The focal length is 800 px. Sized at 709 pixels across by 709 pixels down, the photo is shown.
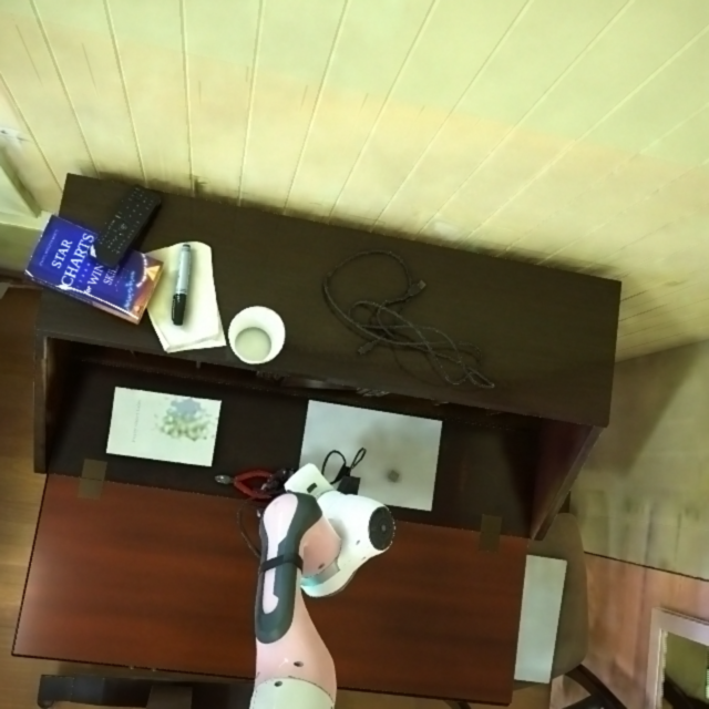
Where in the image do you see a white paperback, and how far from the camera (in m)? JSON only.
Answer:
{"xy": [176, 439], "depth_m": 1.532}

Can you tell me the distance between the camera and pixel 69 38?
3.107ft

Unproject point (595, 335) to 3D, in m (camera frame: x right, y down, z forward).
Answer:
(0.442, -0.036, 1.473)

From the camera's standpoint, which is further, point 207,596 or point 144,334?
point 207,596

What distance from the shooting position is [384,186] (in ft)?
4.15

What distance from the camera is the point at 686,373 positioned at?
6.580ft

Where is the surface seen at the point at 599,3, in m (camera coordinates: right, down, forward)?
(0.227, -0.324, 0.743)

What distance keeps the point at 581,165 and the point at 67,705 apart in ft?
6.47

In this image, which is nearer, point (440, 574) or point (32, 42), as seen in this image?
point (32, 42)

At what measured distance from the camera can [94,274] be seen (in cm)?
129.3

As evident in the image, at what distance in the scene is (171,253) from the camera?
1347 mm

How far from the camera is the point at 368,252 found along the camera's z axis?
4.621 feet

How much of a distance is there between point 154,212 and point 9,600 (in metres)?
1.39

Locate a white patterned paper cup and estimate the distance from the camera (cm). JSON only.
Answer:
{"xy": [267, 335], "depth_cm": 135.2}

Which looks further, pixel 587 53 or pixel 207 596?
pixel 207 596

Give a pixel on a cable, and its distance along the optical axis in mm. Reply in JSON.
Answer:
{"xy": [418, 288], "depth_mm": 1410}

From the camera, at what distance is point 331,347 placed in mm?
1379

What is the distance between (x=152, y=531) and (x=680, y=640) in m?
1.21

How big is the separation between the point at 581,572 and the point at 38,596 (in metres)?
1.28

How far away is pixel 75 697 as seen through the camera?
6.856 ft

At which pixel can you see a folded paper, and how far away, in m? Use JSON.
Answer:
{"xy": [199, 312], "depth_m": 1.341}
